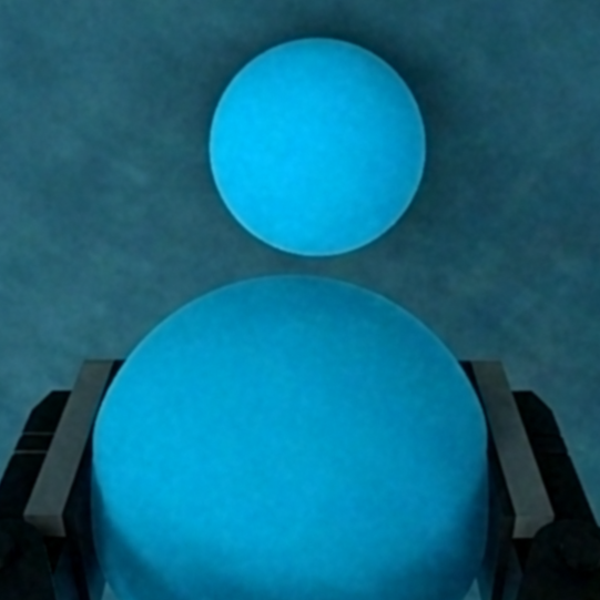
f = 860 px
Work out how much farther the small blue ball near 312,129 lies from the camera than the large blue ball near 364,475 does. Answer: 2.7 inches
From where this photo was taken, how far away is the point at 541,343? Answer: 10.4 inches
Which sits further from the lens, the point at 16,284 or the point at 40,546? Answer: The point at 16,284
